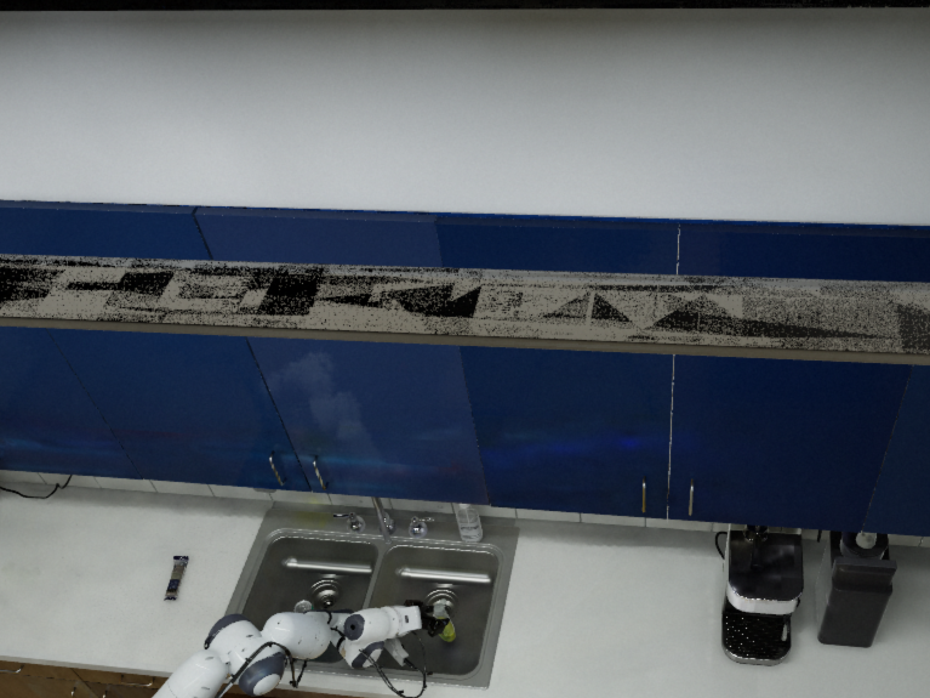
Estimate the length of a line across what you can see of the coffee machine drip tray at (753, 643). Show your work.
Physical span: about 19.0 cm
Edge pixels: (721, 637), (791, 643)
Apparent span = sqrt((791 - 721)^2 + (643 - 637)^2) = 70 px
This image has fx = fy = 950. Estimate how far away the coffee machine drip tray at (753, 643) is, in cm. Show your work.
Distance = focal length * physical span / apparent span = 950 * 19.0 / 70 = 257.9 cm
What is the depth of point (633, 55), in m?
1.43
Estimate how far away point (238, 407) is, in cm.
217.1
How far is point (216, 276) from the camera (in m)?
1.05
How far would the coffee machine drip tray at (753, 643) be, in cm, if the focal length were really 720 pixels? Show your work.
Distance = focal length * physical span / apparent span = 720 * 19.0 / 70 = 195.4 cm
